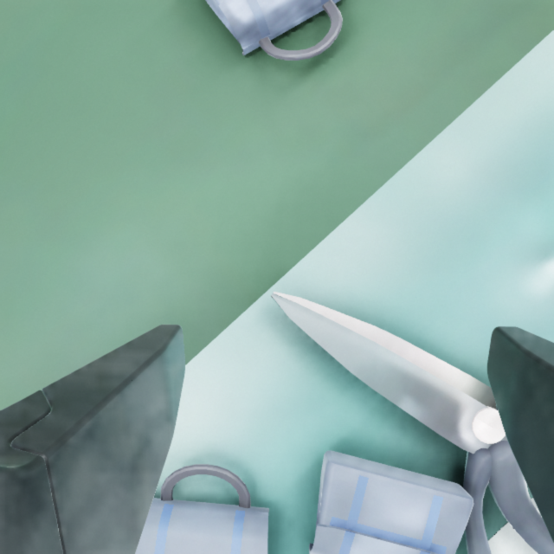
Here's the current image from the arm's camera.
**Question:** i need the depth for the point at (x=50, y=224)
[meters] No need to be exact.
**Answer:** 0.20 m.

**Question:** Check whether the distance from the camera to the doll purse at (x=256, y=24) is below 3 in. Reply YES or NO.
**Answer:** NO.

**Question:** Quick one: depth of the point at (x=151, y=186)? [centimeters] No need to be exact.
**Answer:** 20 cm.

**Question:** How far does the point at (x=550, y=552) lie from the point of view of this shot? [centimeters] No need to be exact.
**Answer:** 18 cm.

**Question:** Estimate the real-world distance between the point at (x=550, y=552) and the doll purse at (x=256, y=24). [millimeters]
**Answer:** 192 mm.

